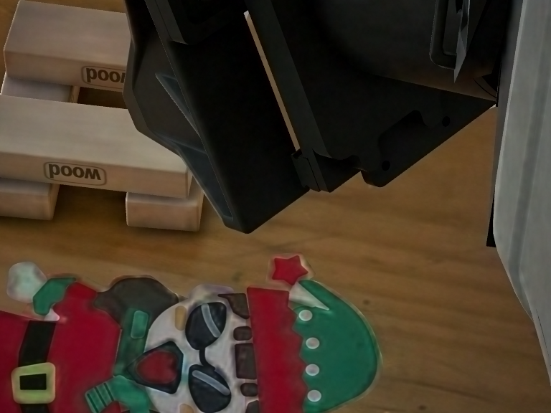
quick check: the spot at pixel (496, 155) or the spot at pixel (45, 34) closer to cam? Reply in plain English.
Going with the spot at pixel (496, 155).
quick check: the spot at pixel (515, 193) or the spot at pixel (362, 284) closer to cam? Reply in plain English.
Going with the spot at pixel (515, 193).
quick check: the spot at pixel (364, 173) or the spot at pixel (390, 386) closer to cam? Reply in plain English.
Going with the spot at pixel (364, 173).
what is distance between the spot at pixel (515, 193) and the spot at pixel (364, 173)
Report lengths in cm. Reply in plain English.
Roughly 19.4 cm.
